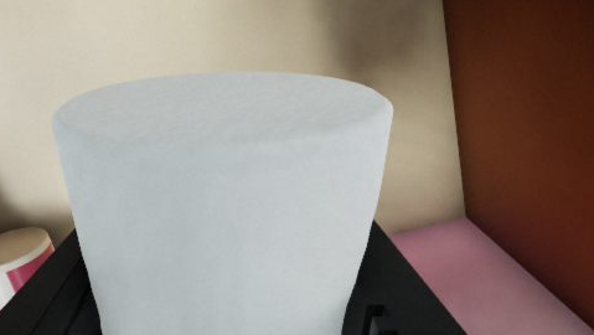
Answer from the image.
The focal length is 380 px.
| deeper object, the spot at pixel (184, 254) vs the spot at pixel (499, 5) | The spot at pixel (499, 5) |
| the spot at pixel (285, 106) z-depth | 4.5 centimetres |
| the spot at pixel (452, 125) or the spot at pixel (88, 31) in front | The spot at pixel (88, 31) |
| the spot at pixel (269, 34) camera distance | 17.0 centimetres |
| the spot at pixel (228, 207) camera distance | 3.4 centimetres |
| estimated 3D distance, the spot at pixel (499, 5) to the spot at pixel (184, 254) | 14.2 centimetres |
